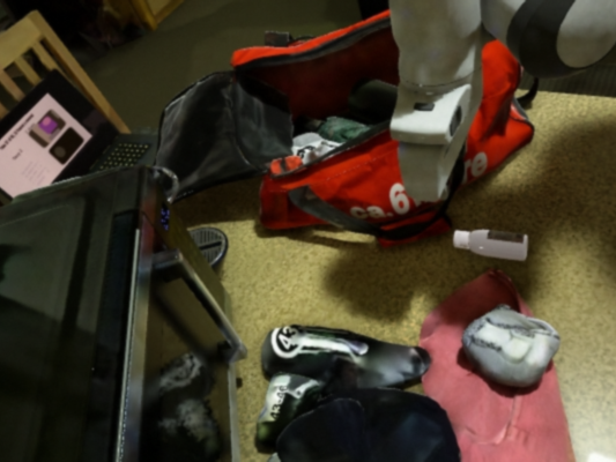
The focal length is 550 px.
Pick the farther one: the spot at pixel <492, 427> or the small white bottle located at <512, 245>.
small white bottle located at <512, 245>
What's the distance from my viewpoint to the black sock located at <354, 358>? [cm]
70
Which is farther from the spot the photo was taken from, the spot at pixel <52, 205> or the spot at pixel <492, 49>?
spot at pixel <492, 49>
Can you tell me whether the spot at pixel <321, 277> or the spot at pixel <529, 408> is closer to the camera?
spot at pixel <529, 408>
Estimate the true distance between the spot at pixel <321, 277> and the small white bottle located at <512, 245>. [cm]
27
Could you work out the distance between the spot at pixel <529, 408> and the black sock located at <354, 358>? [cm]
21
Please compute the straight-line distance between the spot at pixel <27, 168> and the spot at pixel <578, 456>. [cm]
132
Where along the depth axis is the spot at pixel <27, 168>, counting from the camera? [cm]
137
